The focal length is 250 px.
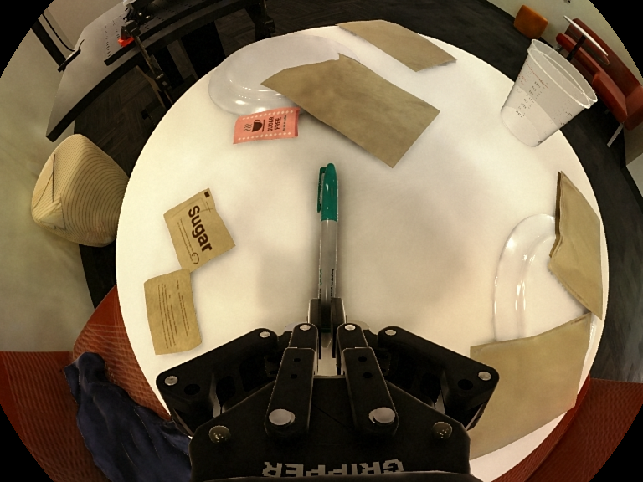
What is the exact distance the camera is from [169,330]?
0.520 feet

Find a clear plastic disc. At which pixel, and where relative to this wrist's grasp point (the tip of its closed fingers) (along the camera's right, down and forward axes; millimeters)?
(534, 285), offset (178, -8, -3)

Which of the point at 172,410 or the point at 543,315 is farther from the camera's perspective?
the point at 543,315

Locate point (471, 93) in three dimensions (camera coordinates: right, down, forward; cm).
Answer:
(19.2, -18.9, 23.7)

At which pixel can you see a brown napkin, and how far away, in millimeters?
(578, 215), 182 millimeters

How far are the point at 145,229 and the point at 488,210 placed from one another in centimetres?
31.2

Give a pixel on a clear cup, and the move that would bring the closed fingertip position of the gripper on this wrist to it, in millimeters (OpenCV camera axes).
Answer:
[535,116], offset (227, -179, 16)

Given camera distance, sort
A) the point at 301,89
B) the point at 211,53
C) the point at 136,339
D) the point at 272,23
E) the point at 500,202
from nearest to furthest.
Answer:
the point at 136,339, the point at 500,202, the point at 301,89, the point at 272,23, the point at 211,53

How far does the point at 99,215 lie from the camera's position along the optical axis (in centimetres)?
75.8

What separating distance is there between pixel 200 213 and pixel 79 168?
0.962 m

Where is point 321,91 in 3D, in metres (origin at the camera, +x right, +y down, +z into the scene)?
(0.000, -0.149, 0.217)

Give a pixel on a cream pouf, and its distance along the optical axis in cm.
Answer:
(70, 195), 58.7 cm

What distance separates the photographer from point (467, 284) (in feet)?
0.557

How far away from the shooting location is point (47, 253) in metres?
0.589

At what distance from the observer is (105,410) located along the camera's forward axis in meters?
0.318

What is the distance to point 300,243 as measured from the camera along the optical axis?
18.1cm

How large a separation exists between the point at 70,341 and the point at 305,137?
1068mm

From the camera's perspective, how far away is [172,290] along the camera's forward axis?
0.168 m

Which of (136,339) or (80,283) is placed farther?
(80,283)

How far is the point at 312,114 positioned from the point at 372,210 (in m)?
0.108

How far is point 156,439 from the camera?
31.4cm

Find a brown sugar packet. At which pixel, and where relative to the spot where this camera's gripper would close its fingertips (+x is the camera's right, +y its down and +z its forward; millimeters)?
(192, 219), offset (-108, -63, 28)
